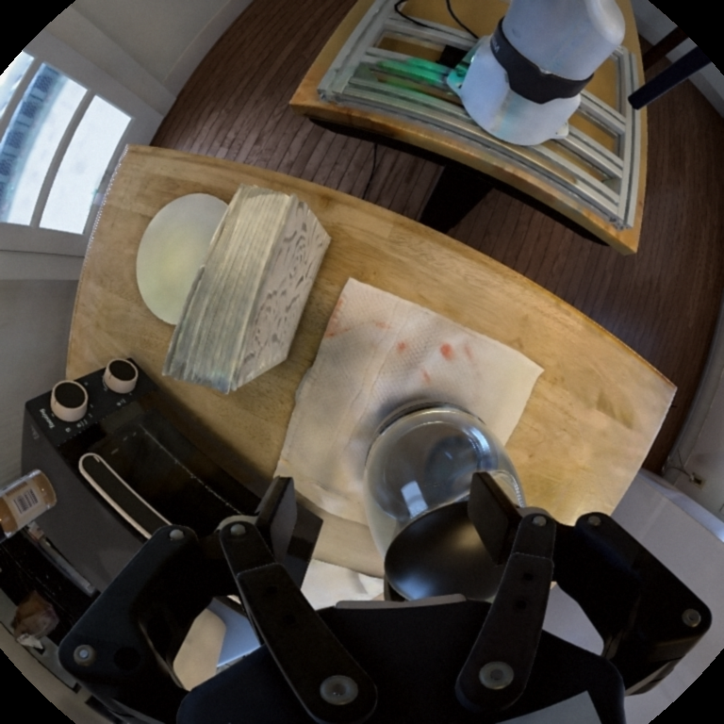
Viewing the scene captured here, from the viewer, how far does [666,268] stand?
1.09 m

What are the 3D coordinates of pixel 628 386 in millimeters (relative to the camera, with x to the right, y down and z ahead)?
(403, 38, 362)

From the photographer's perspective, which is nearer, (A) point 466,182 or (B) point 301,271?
(B) point 301,271

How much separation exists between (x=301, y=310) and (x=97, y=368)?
374 millimetres

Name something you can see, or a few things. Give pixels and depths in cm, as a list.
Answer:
- spice bottle (28,496): 16.9 cm

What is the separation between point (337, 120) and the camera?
1.275 ft

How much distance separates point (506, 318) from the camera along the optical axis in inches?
14.05

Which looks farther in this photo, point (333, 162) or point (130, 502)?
point (333, 162)

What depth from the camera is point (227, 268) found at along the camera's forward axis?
191mm

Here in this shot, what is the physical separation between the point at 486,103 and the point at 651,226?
63.72 inches

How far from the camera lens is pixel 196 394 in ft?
1.29

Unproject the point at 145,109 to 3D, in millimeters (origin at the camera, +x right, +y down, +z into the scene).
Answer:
(-1034, -1205, 921)

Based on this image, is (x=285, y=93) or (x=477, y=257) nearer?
(x=477, y=257)

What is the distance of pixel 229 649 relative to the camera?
22.9 centimetres

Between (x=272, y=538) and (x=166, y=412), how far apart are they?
339mm

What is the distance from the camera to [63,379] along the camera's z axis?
1.20 metres

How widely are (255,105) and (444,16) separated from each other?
3.738ft

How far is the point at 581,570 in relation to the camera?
67 mm
